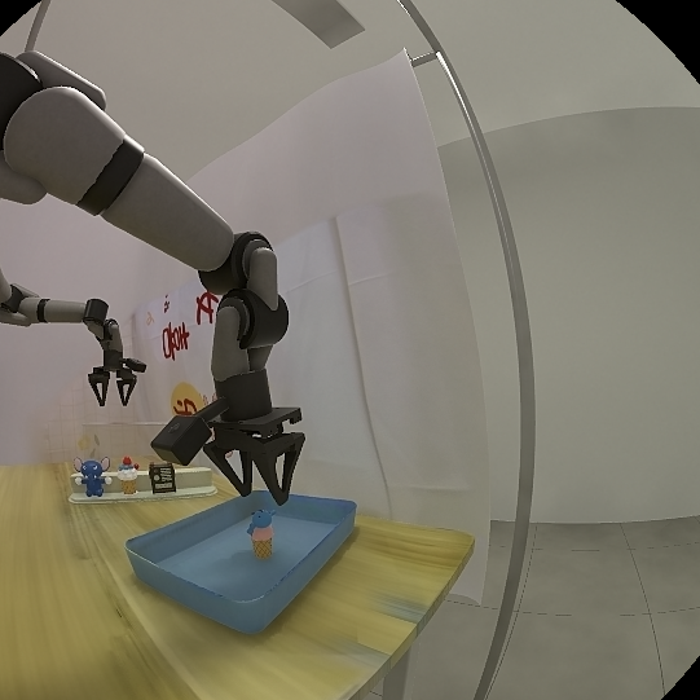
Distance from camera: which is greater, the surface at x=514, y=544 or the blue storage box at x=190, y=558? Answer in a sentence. Between the surface at x=514, y=544 and the blue storage box at x=190, y=558, the object deeper in the scene is the surface at x=514, y=544.
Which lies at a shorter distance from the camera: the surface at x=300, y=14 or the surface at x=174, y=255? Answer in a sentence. Of the surface at x=174, y=255 and the surface at x=300, y=14, the one nearer the lens is the surface at x=174, y=255.
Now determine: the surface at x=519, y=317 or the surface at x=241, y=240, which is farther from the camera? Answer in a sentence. In terms of distance to the camera, between the surface at x=519, y=317 and the surface at x=241, y=240 the larger belongs to the surface at x=519, y=317.
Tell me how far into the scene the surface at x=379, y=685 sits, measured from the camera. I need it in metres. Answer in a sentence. Looking through the camera, the surface at x=379, y=685 is about 0.605 metres away.
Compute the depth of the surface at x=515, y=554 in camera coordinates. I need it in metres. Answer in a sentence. The surface at x=515, y=554 lies at roughly 0.364 metres from the camera.
